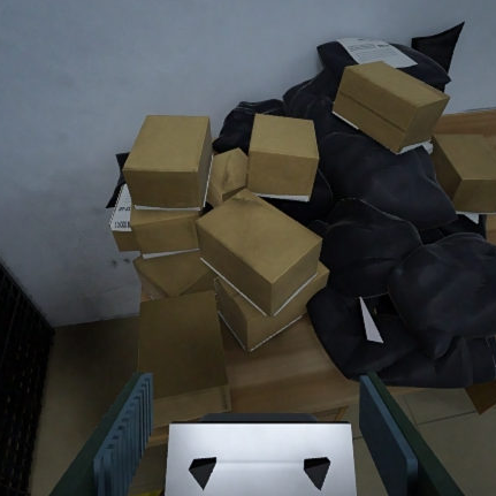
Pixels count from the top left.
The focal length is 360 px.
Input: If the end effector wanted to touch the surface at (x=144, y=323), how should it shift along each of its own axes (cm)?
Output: left by 12.6 centimeters; down by 7.6 centimeters; forward by 26.7 centimeters
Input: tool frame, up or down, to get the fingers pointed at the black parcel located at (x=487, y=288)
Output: down
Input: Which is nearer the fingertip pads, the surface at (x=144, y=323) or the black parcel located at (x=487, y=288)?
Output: the surface at (x=144, y=323)
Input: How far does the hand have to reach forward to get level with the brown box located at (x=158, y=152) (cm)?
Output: around 31.3 centimeters
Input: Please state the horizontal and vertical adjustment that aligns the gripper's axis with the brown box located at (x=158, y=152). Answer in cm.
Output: left by 11.9 centimeters; up by 12.5 centimeters
